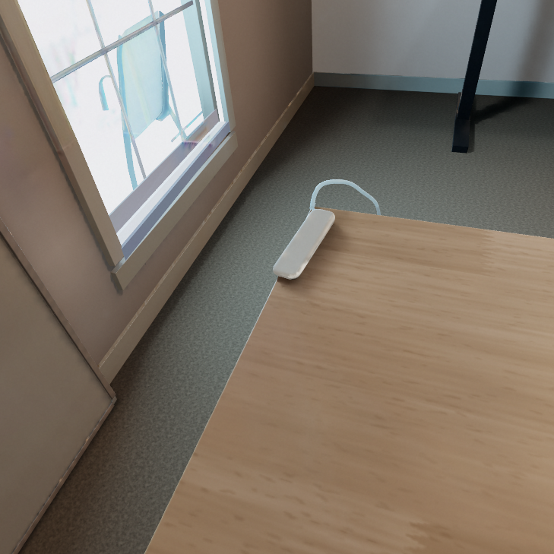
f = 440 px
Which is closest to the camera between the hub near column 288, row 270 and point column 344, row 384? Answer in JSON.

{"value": "point column 344, row 384"}

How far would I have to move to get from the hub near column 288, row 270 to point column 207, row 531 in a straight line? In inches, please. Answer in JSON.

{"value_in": 5.3}

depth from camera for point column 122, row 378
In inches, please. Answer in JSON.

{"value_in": 50.8}

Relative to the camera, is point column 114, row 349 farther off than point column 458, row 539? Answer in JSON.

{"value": true}

